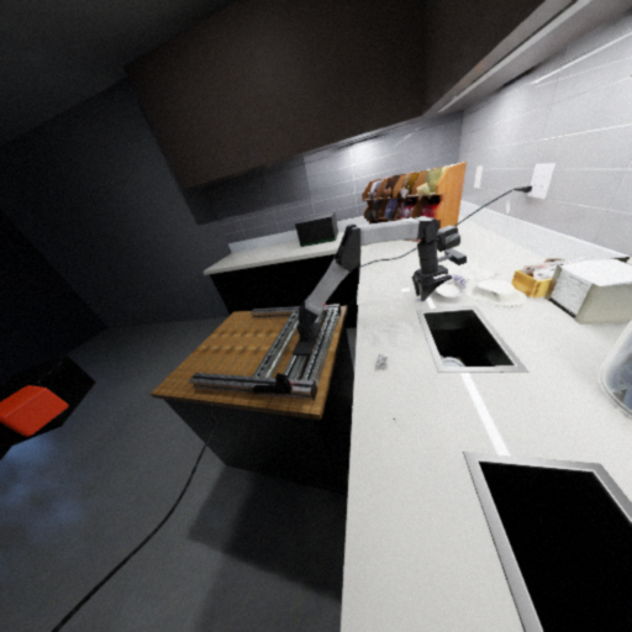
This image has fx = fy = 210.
Q: Q: distance between the steel napkin holder at x=604, y=291 and the white thin paper towel at x=385, y=331?
A: 0.507 metres
Q: Which one is closer to the lens, the large white paper towel at x=374, y=293 or pixel x=506, y=575, in this image?
A: Pixel x=506, y=575
Q: How far is the steel napkin holder at x=604, y=291 from where the picture was taken?
A: 0.507 metres
Q: Does pixel x=343, y=475 lie farther from the camera than the white thin paper towel at x=385, y=331? Return a boolean.
A: True
Q: Range to pixel x=335, y=187?
A: 1.888 metres
